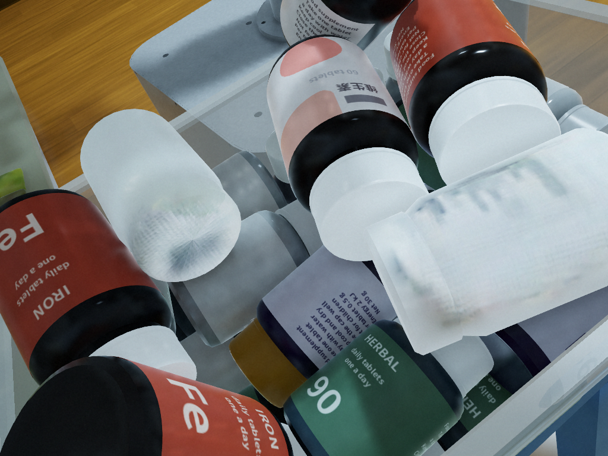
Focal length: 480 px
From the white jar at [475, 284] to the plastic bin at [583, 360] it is four centimetres.
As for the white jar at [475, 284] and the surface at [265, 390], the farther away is the surface at [265, 390].
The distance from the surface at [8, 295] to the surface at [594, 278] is twenty-two centimetres.
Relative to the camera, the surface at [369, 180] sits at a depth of eighteen centimetres.
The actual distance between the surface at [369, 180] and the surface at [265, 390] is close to eleven centimetres.
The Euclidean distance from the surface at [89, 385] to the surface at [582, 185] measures sixteen centimetres.
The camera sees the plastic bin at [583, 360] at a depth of fourteen centimetres.
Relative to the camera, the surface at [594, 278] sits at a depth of fifteen centimetres.
